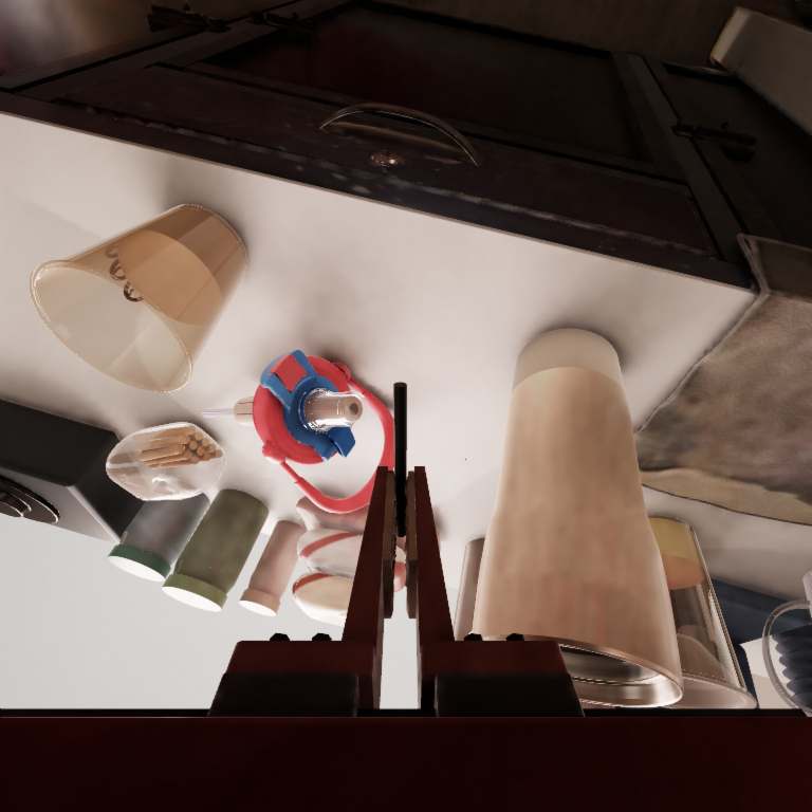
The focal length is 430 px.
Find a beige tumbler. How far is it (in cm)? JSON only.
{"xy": [585, 577], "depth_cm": 17.4}
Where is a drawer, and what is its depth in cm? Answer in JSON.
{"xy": [409, 160], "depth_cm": 30.5}
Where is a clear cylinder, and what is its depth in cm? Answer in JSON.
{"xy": [314, 413], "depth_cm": 32.6}
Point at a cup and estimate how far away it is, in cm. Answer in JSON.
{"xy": [176, 263], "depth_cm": 24.8}
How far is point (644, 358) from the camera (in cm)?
29.9
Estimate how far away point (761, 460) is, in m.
0.337
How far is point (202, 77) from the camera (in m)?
0.372
